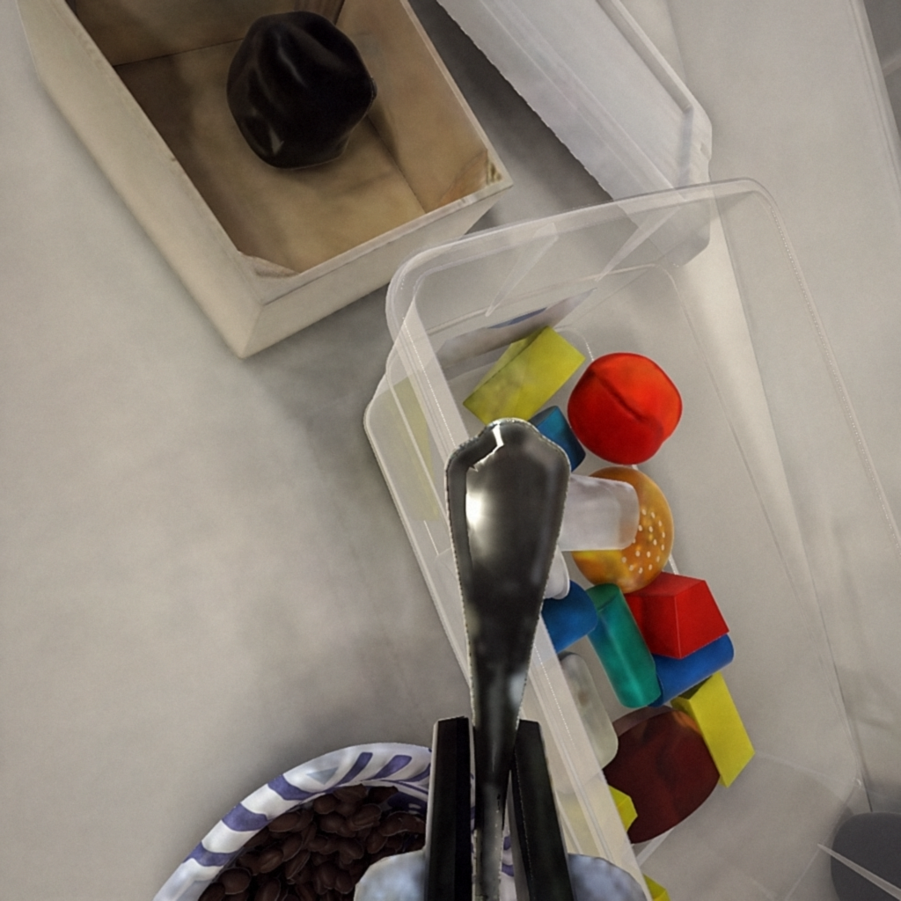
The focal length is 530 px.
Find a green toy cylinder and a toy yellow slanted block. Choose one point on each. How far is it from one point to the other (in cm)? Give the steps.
Green toy cylinder: at (622, 657), depth ~ 27.6 cm
Toy yellow slanted block: at (523, 361), depth ~ 26.9 cm
Difference across the image ~ 16.2 cm
Depth difference = 27.6 - 26.9 = 0.7 cm
Total distance = sqrt(difference across the image**2 + depth difference**2) = sqrt(16.2**2 + 0.7**2) = 16.2 cm
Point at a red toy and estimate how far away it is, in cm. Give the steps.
Pixel: (648, 411)
Opposite edges: (588, 449), (658, 366)
Span in the image = sqrt((658 - 588)**2 + (449 - 366)**2) = 109 px
Physical span ~ 5.7 cm
Depth = focal length * physical span / span in the image = 530 * 5.7 / 109 = 27.7 cm
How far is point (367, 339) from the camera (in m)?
0.262
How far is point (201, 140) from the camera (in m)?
0.233
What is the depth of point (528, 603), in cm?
8.8
